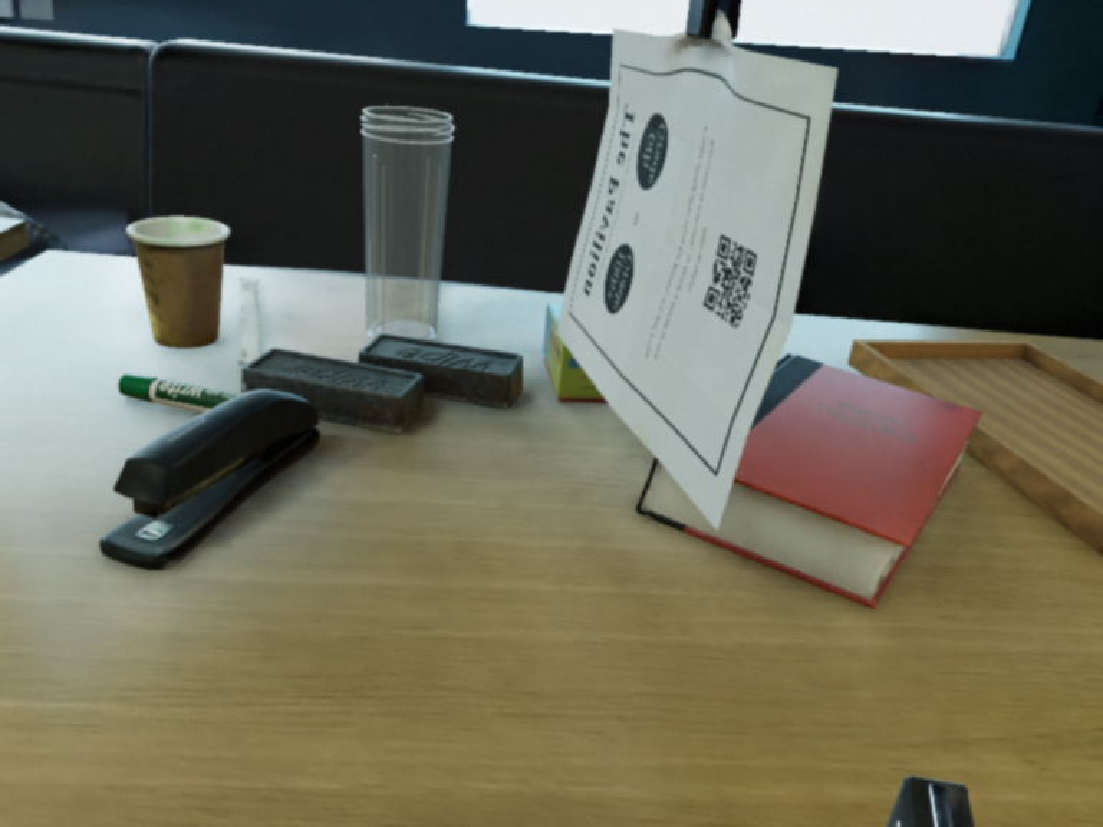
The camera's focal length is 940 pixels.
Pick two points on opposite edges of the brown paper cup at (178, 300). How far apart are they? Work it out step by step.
Real size ≈ 11.5 cm
Edge pixels: (178, 217), (178, 348)
Apparent size = 348 - 217 = 131 px
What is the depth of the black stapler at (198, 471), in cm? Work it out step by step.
Real size ≈ 15.0 cm
Edge pixels: (102, 553), (291, 395)
Apparent size = √((291 - 102)² + (553 - 395)²) = 246 px
Distance from the camera = focal length · real size / apparent size = 940 · 15.0 / 246 = 57.3 cm
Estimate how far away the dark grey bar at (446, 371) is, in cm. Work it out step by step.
Real size ≈ 13.3 cm
Edge pixels: (357, 357), (522, 383)
Apparent size = √((522 - 357)² + (383 - 357)²) = 167 px
Distance from the camera = focal length · real size / apparent size = 940 · 13.3 / 167 = 74.9 cm
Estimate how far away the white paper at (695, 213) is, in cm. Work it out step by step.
Real size ≈ 22.3 cm
Edge pixels: (651, 452), (730, 31)
Apparent size = √((730 - 651)² + (452 - 31)²) = 428 px
Distance from the camera = focal length · real size / apparent size = 940 · 22.3 / 428 = 49.0 cm
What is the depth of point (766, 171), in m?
0.44
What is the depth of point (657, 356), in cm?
53.1
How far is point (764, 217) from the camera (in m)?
0.44
